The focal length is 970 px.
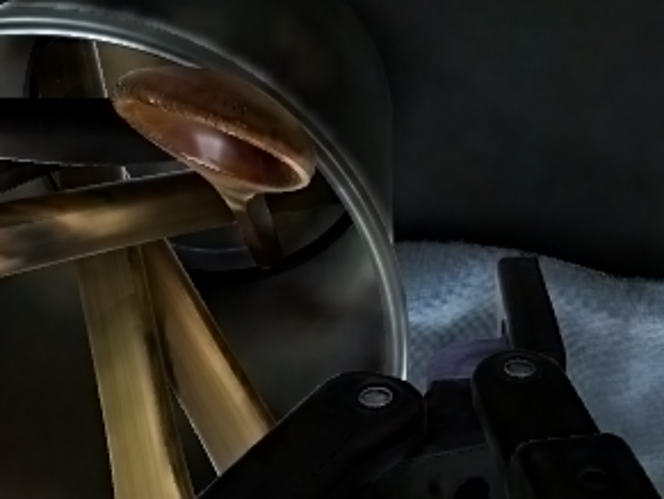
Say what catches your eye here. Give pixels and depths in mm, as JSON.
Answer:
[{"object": "dark spoon", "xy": [231, 110], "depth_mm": 148}, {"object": "black spatula", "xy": [51, 119], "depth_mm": 215}]

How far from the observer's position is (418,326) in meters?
0.367

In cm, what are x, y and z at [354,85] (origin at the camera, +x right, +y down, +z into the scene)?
(0.6, -4.4, 25.6)

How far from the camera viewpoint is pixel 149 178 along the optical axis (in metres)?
0.265

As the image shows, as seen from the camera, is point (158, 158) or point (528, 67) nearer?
point (158, 158)

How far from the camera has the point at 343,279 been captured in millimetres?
325

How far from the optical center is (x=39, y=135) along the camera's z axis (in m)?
0.217

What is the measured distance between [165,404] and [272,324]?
93mm

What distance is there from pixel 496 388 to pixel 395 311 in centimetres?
8.1

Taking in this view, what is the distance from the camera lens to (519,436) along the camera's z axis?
10.7 cm

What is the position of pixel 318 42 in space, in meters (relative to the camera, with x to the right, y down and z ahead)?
(-0.003, -0.054, 0.251)

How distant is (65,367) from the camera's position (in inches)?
12.19

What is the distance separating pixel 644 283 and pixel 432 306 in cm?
7.9

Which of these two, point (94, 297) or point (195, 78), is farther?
point (94, 297)

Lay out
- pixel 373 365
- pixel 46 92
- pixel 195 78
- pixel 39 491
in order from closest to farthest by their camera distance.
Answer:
1. pixel 195 78
2. pixel 373 365
3. pixel 39 491
4. pixel 46 92

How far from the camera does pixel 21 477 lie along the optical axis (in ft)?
0.877

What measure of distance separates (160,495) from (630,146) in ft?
0.683

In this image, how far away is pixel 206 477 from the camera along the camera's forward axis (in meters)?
0.273
